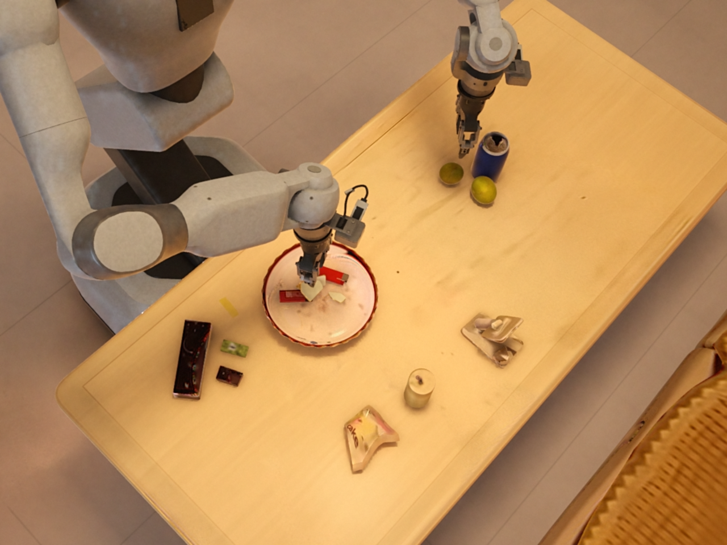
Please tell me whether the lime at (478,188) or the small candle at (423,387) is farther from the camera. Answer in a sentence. Given the lime at (478,188) and the small candle at (423,387), the farther one from the lens is the lime.
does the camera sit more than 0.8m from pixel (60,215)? Yes.
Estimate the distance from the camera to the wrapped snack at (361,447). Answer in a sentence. The depth at the wrapped snack at (361,447) is 1.47m.
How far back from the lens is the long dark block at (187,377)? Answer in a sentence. The camera is separated from the long dark block at (187,377) by 1.52m.
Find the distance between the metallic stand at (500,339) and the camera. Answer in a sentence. The camera is separated from the metallic stand at (500,339) by 1.53m.
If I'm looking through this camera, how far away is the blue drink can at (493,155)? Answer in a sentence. In this image, the depth of the blue drink can at (493,155) is roughly 1.69m.
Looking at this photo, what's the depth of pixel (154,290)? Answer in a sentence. Seen from the camera, pixel (154,290) lies at a depth of 1.79m.
